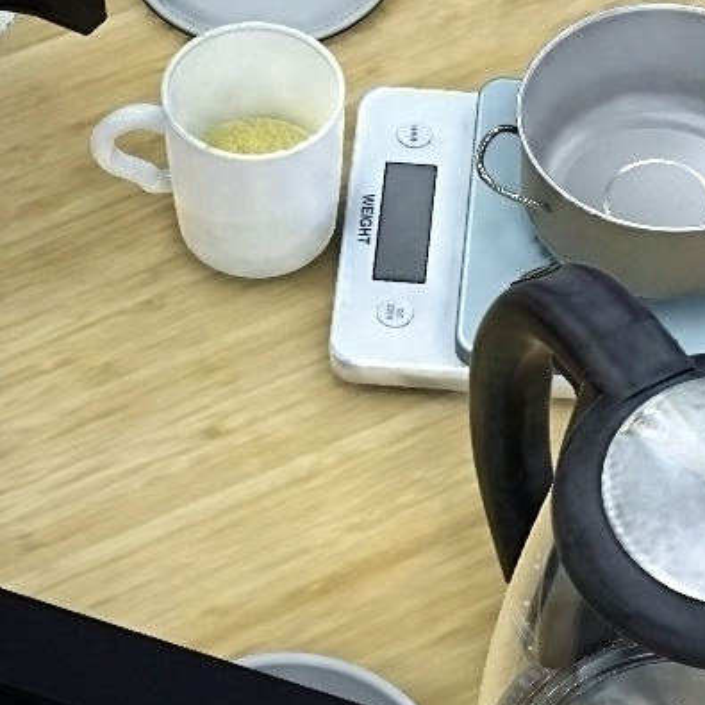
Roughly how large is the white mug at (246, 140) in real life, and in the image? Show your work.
Real size ≈ 9.8 cm
Edge pixels: (169, 63), (334, 228)
Apparent size = sqrt((334 - 169)^2 + (228 - 63)^2) = 233 px
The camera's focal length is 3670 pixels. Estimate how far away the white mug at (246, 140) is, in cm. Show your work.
Distance = focal length * real size / apparent size = 3670 * 9.8 / 233 = 154.4 cm
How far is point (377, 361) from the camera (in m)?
1.47
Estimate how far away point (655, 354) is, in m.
1.20
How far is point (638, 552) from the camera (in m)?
1.15
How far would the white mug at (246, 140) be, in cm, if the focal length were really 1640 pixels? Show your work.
Distance = focal length * real size / apparent size = 1640 * 9.8 / 233 = 69.0 cm
